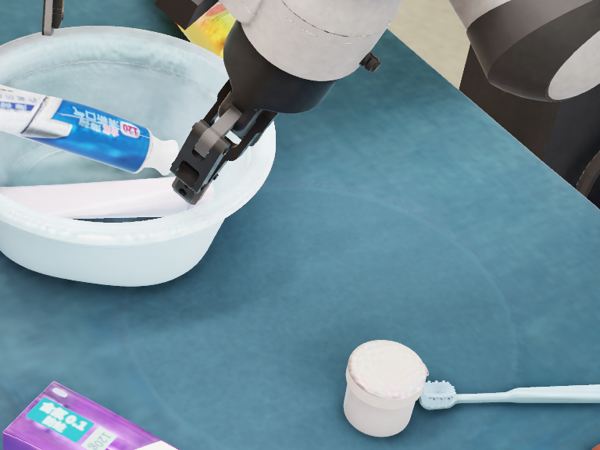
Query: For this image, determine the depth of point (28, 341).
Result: 97.5cm
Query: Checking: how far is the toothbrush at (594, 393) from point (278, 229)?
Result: 28.3cm
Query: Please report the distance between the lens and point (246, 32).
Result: 81.1cm
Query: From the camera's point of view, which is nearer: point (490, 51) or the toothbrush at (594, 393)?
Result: point (490, 51)
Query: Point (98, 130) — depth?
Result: 106.1cm
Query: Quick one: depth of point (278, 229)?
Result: 109.8cm
